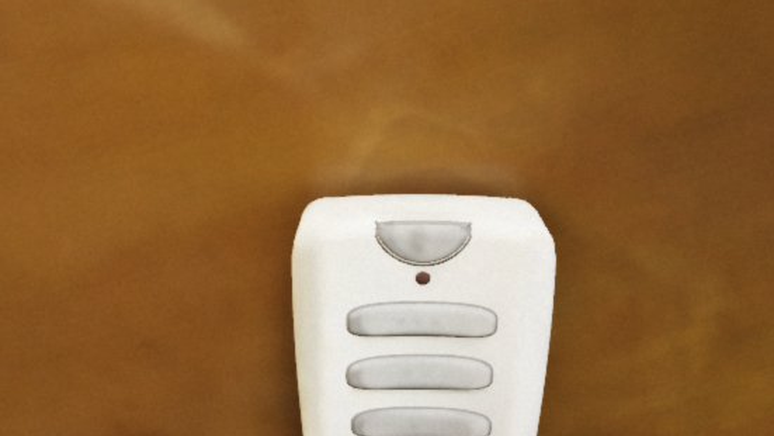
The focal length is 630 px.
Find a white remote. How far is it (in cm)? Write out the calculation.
Pixel: (371, 307)
Edges: (300, 417), (539, 417)
Apparent span = 539 − 300 = 239 px
Physical span ≈ 4.6 cm
Depth = focal length × physical span ÷ apparent span = 630 × 4.6 ÷ 239 = 12.1 cm
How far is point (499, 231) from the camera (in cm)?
11.4
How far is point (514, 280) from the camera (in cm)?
11.5
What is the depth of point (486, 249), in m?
0.115
